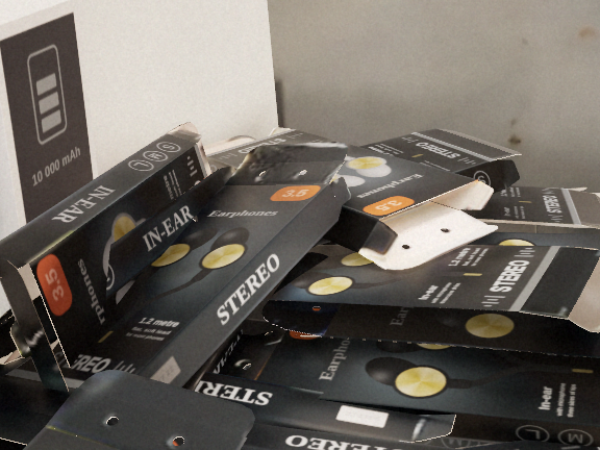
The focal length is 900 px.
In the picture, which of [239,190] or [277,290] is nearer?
[277,290]

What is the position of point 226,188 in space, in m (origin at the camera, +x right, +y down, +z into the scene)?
(-0.040, -0.020, 0.492)

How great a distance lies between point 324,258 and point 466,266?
0.078 m

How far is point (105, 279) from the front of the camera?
40.1 centimetres

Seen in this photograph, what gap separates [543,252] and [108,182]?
0.683ft

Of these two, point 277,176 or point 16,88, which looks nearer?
point 16,88

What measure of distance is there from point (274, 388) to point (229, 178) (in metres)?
0.156

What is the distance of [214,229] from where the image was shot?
0.448 m

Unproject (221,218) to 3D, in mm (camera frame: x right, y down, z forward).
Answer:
(-40, -3, 458)

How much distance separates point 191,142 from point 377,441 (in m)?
0.218

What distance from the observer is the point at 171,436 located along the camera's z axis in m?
0.310

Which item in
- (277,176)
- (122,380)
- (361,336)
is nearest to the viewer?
(122,380)

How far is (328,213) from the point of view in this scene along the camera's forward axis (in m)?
0.453

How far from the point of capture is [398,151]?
57.0 centimetres

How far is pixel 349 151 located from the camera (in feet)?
1.791

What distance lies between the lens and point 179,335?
14.53 inches

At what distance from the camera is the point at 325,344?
40.8 cm
